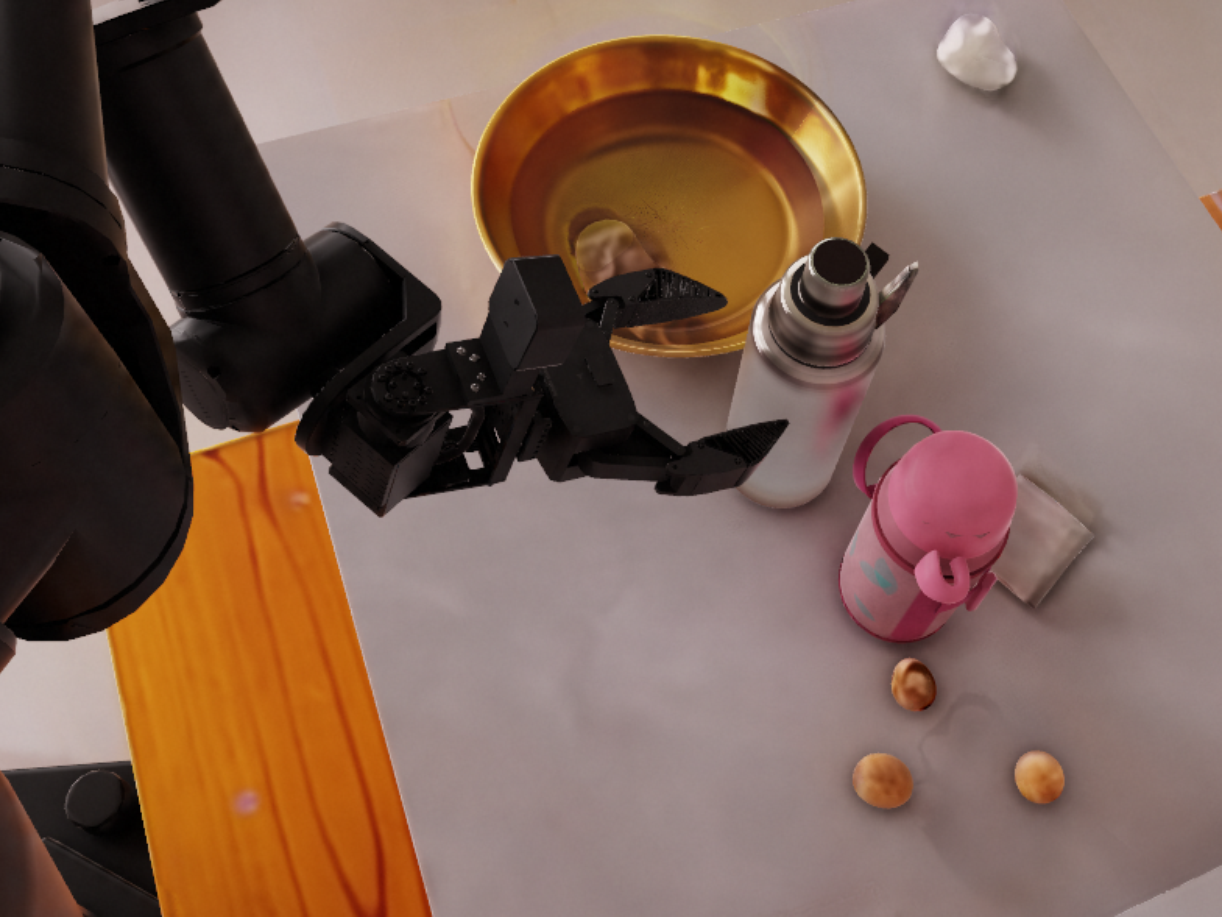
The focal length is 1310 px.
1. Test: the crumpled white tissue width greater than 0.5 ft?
No.
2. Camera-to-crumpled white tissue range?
The distance from the camera to the crumpled white tissue is 4.0 ft.
